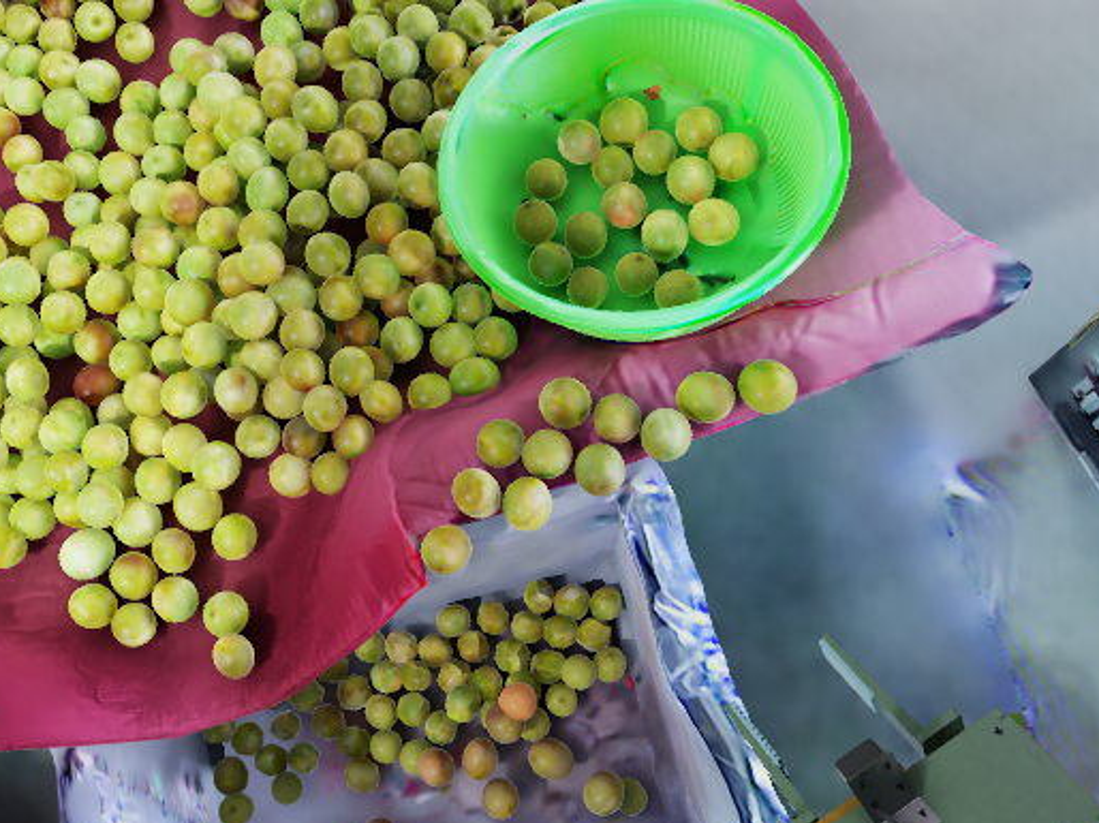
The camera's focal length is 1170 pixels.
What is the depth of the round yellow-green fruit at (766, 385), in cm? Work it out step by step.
Physical span ≈ 3.7 cm
Endpoints: (754, 361), (780, 412)
Apparent span = √((780 − 754)² + (412 − 361)²) = 57 px
Depth = focal length × physical span ÷ apparent span = 1170 × 3.7 ÷ 57 = 75.9 cm
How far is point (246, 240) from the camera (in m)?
0.892
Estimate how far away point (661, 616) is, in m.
0.846
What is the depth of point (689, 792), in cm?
97.4
